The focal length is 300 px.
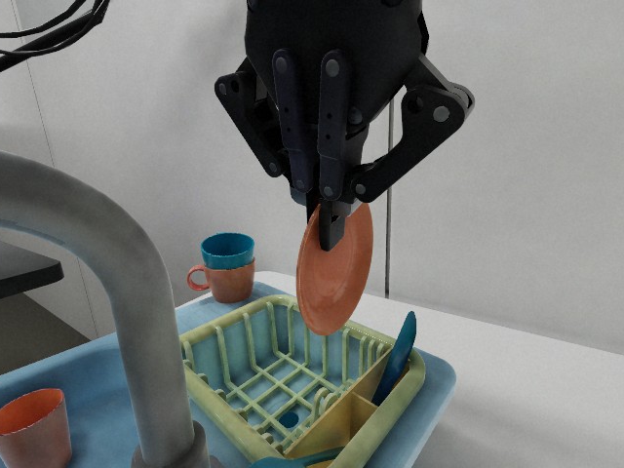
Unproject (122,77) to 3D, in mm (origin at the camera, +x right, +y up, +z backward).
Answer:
(-542, 448, -861)

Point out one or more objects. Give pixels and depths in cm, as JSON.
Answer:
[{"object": "blue cup", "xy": [235, 245], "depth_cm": 36.2}, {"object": "orange small cup", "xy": [27, 439], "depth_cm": 19.7}, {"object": "blue toy utensil", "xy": [394, 364], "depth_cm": 22.8}, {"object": "orange plate", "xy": [341, 281], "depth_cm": 21.4}, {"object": "yellow dish rack", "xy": [327, 425], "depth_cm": 18.4}, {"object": "grey toy faucet", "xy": [149, 351], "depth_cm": 9.4}]

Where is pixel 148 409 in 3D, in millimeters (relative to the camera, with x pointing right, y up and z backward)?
(-53, -58, -99)

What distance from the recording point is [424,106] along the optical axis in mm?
110

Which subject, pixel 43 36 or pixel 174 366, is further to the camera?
pixel 43 36

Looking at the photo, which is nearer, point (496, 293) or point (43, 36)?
point (496, 293)

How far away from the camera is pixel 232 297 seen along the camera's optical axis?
1.078 ft

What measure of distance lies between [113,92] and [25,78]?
715 mm

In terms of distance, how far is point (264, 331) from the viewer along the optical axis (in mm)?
327

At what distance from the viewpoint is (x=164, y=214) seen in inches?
35.75

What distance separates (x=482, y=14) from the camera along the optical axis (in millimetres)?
382

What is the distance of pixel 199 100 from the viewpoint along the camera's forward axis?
70.8 cm

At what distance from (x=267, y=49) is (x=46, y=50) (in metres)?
0.329

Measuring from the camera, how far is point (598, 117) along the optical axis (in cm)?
34.6

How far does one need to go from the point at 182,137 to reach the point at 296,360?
0.669 meters

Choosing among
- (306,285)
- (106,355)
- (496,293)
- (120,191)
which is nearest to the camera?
(306,285)

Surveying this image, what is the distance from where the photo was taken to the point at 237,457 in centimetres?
16.6

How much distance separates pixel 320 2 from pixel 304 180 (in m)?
0.076
